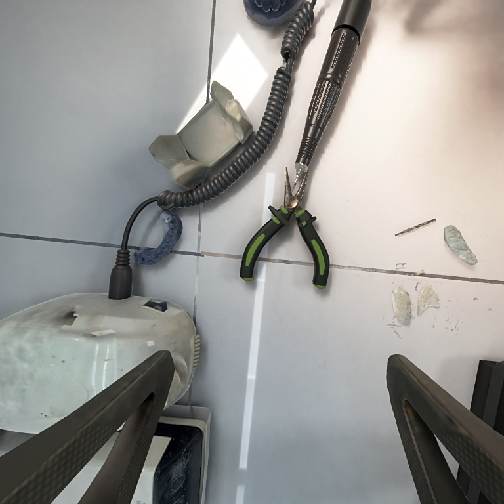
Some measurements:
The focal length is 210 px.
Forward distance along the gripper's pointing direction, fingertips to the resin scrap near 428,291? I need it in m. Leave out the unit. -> 0.114
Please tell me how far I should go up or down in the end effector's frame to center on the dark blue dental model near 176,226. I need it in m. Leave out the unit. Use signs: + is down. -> -0.018
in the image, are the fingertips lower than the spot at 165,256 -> yes
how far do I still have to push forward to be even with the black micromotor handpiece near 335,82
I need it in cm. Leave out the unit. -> 15.7
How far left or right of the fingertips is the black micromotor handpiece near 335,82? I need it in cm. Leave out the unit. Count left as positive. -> -4.2
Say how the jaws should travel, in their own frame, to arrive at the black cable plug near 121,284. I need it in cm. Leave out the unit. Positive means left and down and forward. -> [14.0, 2.4, 8.8]
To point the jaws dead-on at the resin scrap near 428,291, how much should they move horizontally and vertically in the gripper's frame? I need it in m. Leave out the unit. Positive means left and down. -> [-0.145, 0.045]
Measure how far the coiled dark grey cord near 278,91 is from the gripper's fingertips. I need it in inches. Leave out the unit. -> 8.1
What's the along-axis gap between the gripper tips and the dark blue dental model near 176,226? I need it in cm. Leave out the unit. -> 12.1
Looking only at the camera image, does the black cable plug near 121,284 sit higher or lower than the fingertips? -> higher
